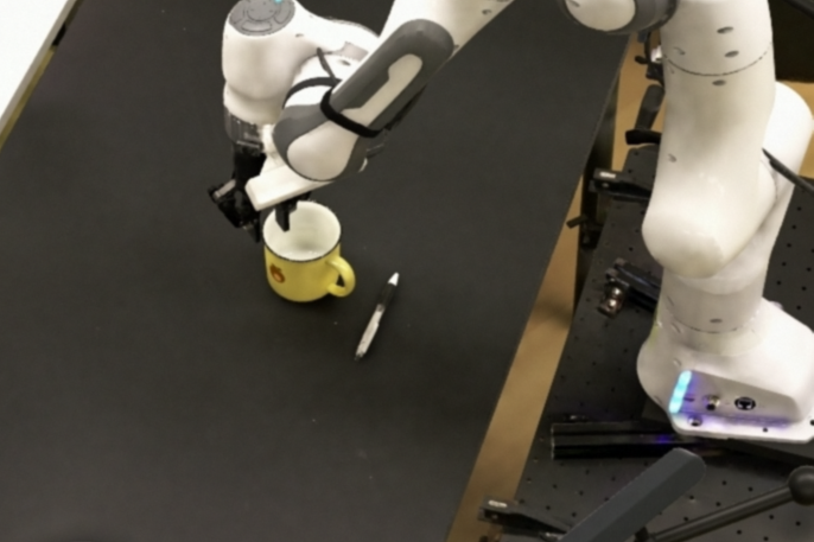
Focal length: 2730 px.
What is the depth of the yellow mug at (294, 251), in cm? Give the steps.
Actual span ≈ 8.9 cm
Edges: (266, 256), (339, 245)
Apparent span = √((339 - 266)² + (256 - 245)²) = 74 px
Depth = focal length × actual span / apparent span = 2730 × 8.9 / 74 = 328.3 cm
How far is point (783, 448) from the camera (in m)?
3.038
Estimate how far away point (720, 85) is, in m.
2.685
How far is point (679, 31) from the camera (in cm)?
265.6
